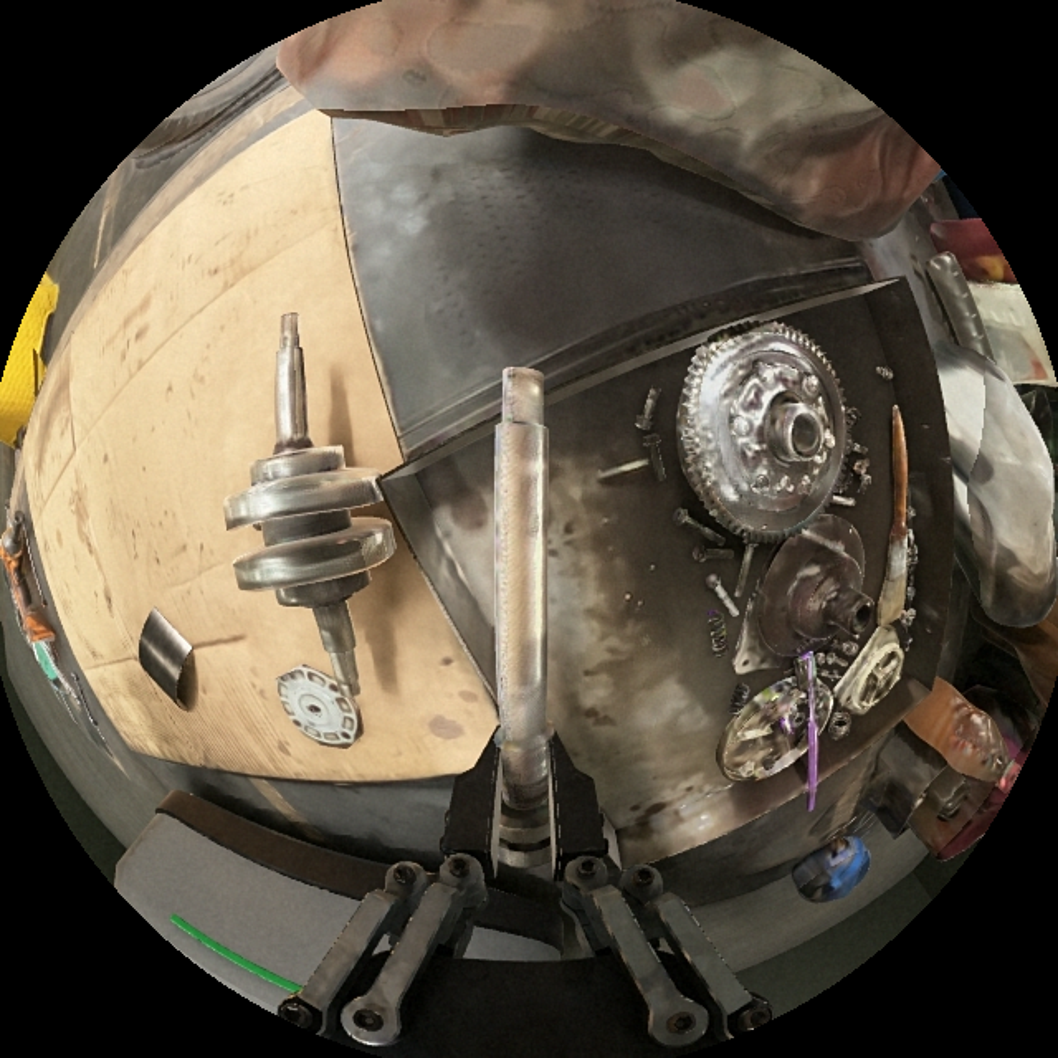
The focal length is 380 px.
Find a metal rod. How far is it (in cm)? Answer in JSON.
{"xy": [524, 490], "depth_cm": 9.9}
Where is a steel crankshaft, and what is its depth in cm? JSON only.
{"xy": [296, 549], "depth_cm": 13.5}
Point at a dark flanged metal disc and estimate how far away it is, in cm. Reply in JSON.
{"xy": [805, 569], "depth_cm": 19.8}
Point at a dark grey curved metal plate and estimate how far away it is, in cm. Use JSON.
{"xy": [162, 658], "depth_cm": 22.3}
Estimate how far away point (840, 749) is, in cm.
22.3
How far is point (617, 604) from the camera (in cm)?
22.2
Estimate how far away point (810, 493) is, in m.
0.169
